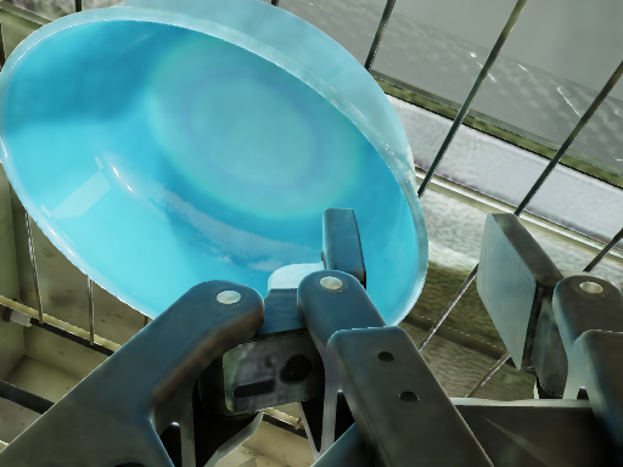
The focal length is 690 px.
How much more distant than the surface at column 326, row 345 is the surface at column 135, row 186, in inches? About 4.6 inches.
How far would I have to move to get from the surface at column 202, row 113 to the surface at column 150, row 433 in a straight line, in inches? About 5.1 inches.
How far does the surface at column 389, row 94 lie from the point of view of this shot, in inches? About 10.4 inches.
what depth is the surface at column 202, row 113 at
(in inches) About 7.9 inches.
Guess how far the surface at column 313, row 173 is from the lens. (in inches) About 8.0 inches.
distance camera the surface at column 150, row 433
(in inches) About 3.4 inches.
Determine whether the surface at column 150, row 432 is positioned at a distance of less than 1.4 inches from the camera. No.
